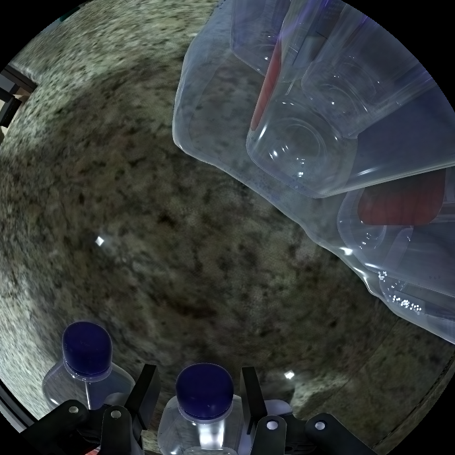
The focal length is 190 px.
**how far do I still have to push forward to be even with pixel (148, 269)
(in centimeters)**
1.8 cm

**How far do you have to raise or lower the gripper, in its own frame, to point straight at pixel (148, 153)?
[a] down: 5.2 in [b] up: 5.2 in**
[b]

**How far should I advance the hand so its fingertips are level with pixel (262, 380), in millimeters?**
17 mm

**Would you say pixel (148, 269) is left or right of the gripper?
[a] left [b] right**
[a]

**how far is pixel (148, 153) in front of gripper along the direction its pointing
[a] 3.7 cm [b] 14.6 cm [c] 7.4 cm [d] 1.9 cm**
[d]

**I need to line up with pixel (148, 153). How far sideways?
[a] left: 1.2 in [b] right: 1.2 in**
[a]

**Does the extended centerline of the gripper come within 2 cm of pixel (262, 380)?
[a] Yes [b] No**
[b]

